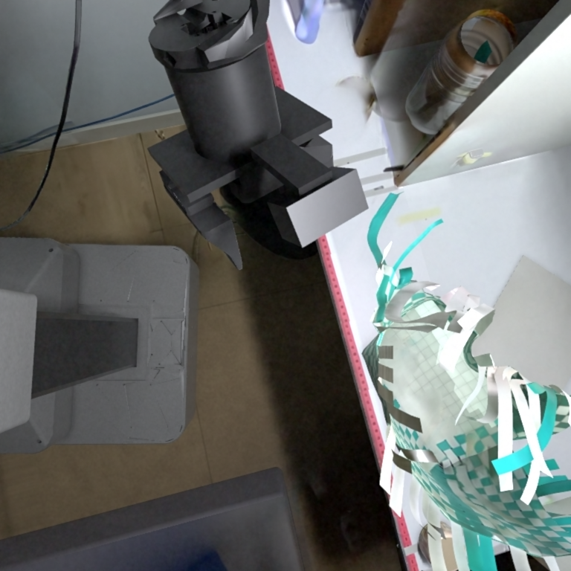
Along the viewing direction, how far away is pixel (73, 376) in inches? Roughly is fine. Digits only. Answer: 28
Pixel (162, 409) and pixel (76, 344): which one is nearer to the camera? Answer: pixel (76, 344)
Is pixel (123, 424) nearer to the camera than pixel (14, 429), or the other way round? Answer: pixel (14, 429)
